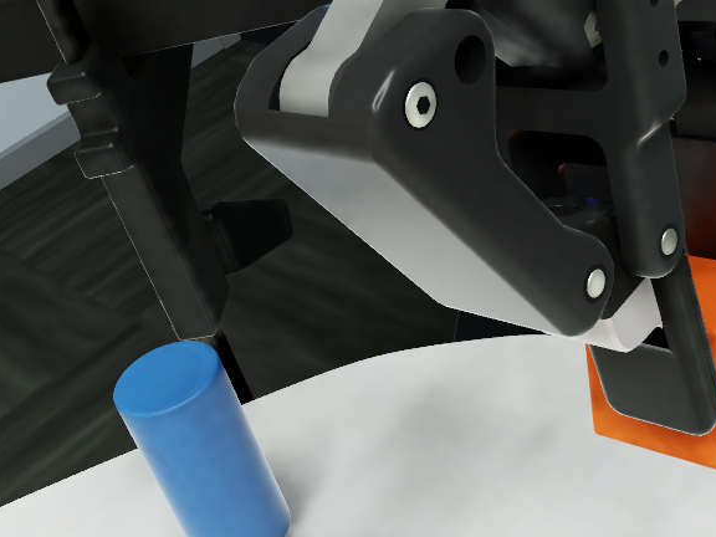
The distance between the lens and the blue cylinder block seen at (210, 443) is 0.316 meters.
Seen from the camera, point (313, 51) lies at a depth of 0.158 meters.
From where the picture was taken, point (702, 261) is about 0.244 meters away.
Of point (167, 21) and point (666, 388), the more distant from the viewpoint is point (167, 21).
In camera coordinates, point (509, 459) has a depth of 0.344 meters.
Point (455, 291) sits 0.186 meters from the camera.
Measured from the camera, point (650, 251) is 0.191 meters away.
